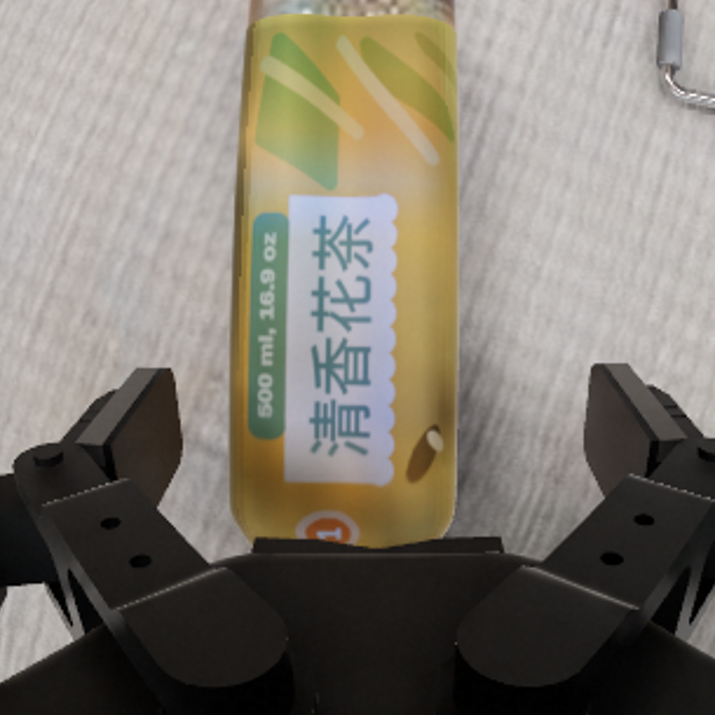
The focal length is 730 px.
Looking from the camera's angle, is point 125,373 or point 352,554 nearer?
point 352,554

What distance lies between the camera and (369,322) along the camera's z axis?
0.562 ft

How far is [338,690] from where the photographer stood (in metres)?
0.065

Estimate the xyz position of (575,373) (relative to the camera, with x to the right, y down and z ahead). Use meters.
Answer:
(0.070, 0.006, 0.228)

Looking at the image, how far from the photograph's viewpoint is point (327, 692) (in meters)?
0.064

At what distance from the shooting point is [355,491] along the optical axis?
17.2cm

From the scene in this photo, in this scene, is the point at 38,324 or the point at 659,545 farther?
the point at 38,324

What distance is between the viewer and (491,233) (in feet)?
0.749

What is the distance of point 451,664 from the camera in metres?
0.066

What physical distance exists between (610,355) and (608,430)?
103 mm

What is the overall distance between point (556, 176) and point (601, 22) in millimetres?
62

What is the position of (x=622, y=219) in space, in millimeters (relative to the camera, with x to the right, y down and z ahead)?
(88, -45, 227)

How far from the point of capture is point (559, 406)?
0.747ft

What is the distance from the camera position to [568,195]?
0.747 feet

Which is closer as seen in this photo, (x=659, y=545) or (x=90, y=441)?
(x=659, y=545)

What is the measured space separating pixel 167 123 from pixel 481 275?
116 mm

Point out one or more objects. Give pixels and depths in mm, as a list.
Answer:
- yellow tea bottle (312, 298): 172 mm

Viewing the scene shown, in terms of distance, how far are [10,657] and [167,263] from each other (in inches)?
6.11
